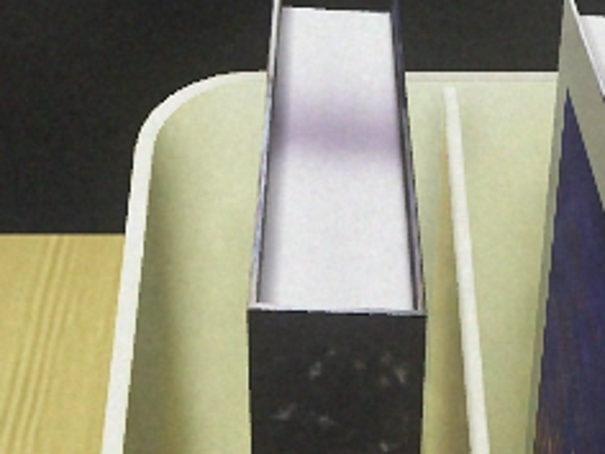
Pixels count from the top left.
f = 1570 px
**Tell me which of the spot at pixel (88, 273) and the grey white book at pixel (360, 232) sits nearer to the lens.**
the grey white book at pixel (360, 232)

**Tell me which of the spot at pixel (403, 188) and the spot at pixel (503, 403) sits nearer to the lens.**
the spot at pixel (403, 188)

**Tell me which of the spot at pixel (411, 386) and the spot at pixel (296, 152) sits nearer to the lens.**
the spot at pixel (411, 386)

